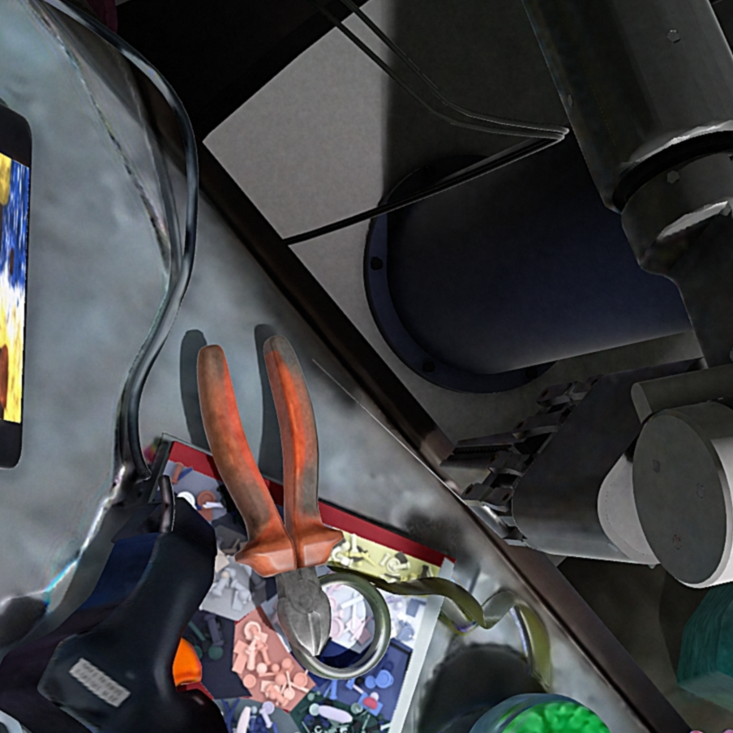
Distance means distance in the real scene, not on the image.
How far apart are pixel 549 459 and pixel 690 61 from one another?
225mm

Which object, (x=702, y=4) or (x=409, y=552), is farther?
(x=409, y=552)

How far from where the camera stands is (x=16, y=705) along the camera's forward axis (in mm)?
874

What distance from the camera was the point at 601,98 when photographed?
25.39 inches

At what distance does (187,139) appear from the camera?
91.8cm

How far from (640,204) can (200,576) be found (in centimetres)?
34.8

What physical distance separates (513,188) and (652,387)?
85.5cm

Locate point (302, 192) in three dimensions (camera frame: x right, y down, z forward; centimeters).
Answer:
(-5.5, -14.9, 165.5)

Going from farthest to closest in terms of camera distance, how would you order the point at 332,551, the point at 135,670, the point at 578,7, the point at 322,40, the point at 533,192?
the point at 322,40 → the point at 533,192 → the point at 332,551 → the point at 135,670 → the point at 578,7

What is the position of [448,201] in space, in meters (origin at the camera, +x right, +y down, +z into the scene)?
(0.067, -0.135, 1.570)

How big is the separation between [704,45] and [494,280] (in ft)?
2.770

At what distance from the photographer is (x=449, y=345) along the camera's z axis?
5.326 feet

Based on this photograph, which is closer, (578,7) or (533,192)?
(578,7)

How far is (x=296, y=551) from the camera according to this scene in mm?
926

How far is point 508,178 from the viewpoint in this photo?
1.467m

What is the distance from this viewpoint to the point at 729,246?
62.6 cm

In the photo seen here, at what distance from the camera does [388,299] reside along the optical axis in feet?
5.453

